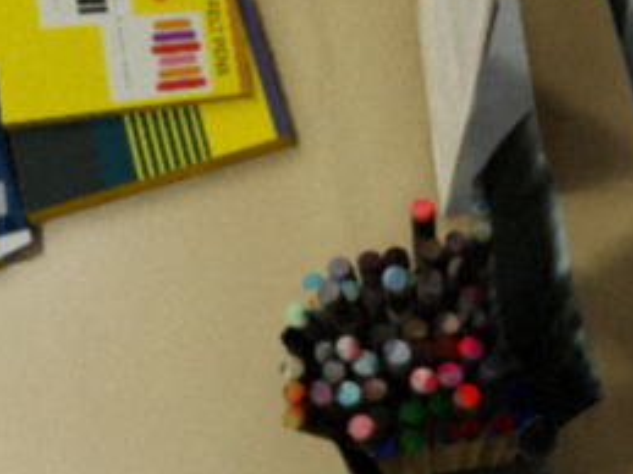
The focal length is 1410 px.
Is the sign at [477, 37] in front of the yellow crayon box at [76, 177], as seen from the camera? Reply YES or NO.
YES

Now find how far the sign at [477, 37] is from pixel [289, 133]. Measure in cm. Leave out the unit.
26.1

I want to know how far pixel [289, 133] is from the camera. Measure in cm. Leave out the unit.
104.5

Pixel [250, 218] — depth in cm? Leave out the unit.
101.9

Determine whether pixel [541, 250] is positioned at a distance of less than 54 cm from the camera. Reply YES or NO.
NO

